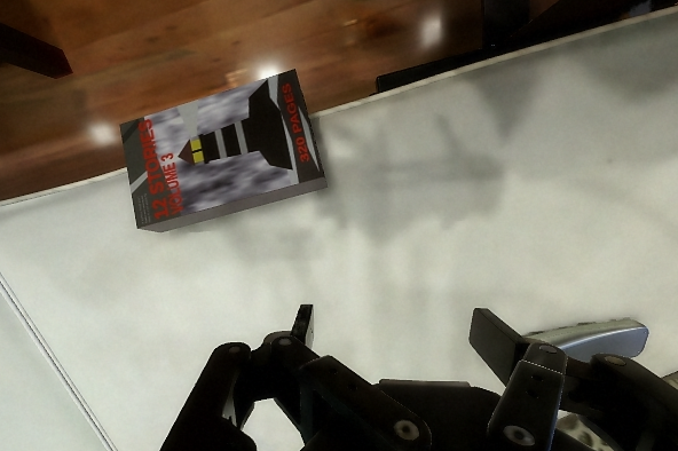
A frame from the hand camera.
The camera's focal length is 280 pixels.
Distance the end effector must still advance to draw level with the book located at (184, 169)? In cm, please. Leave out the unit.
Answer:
9.5
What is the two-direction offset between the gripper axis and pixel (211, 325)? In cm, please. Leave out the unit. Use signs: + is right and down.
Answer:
-17.1, +7.8
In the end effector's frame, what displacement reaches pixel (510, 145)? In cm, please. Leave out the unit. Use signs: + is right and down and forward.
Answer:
+12.1, -10.7, +11.8
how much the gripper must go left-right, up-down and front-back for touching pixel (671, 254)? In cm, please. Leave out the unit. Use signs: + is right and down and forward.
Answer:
+30.2, -0.7, +13.1
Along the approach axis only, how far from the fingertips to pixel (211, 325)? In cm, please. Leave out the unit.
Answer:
11.8
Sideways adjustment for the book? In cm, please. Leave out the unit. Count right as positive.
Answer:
-16.6
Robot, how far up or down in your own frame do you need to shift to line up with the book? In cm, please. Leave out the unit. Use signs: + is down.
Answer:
-8.7
